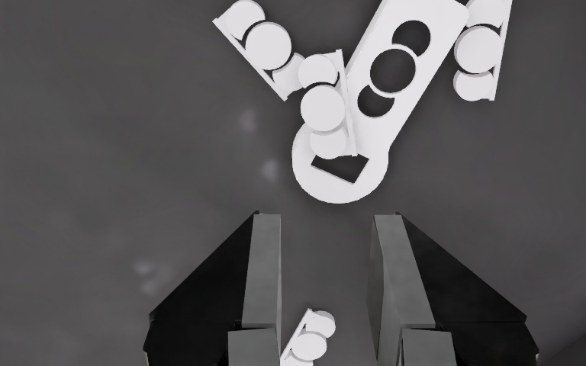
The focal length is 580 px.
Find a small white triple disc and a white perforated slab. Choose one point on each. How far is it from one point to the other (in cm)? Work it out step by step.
Small white triple disc: pixel (469, 52), depth ≈ 13.7 cm
White perforated slab: pixel (316, 180), depth ≈ 14.8 cm
Difference across the image ≈ 4.7 cm
Depth difference = 14.8 - 13.7 = 1.1 cm
Straight-line distance = sqrt(difference across the image^2 + depth difference^2) = sqrt(4.7^2 + 1.1^2) = 4.8 cm
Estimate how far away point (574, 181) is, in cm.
15.6
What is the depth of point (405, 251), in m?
0.118
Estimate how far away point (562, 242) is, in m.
0.165
